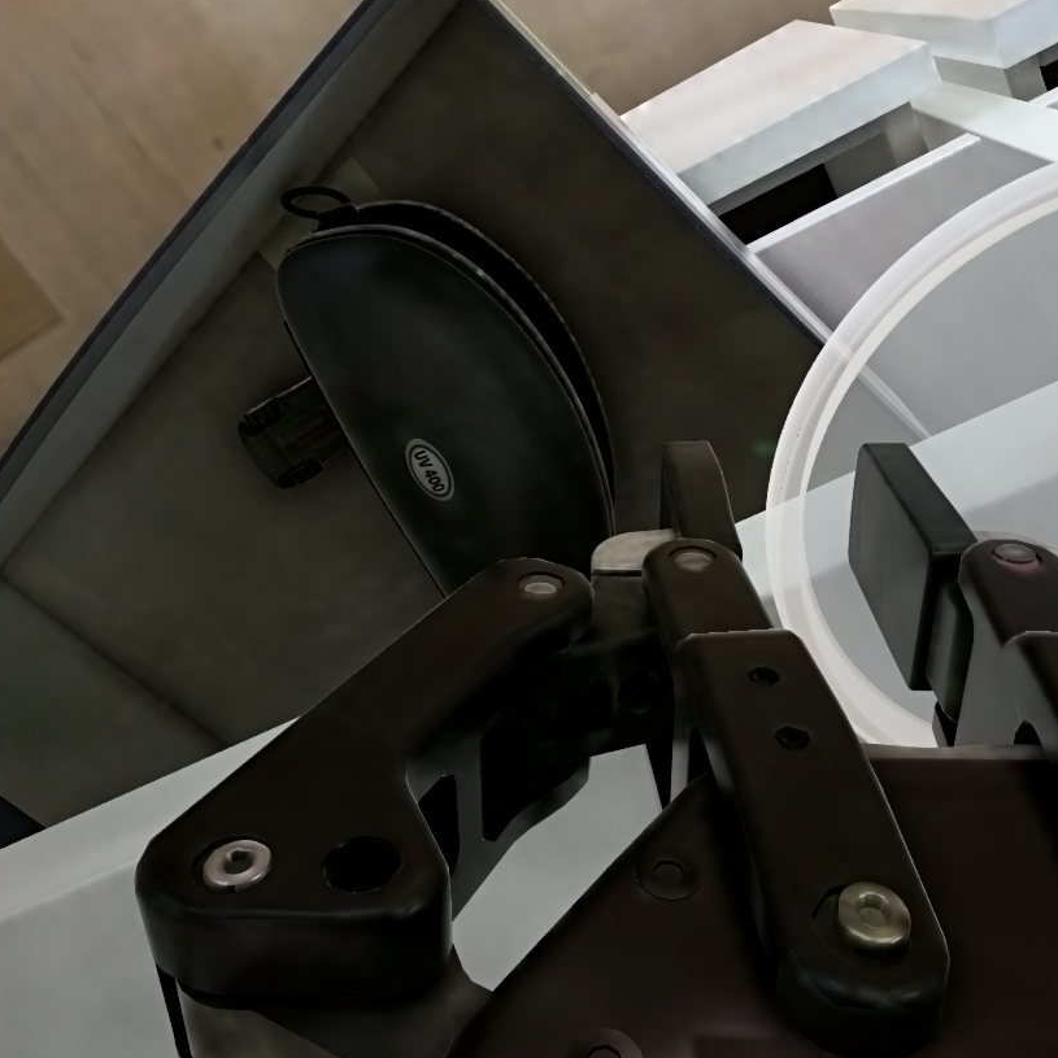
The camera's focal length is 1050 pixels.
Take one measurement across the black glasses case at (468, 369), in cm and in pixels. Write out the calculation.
True span ≈ 8.5 cm
Edges: (344, 438), (563, 318)
Apparent span = sqrt((563 - 344)^2 + (438 - 318)^2) = 250 px
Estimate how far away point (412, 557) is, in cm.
42.1
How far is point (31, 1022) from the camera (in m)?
0.24
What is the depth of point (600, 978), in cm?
7.3
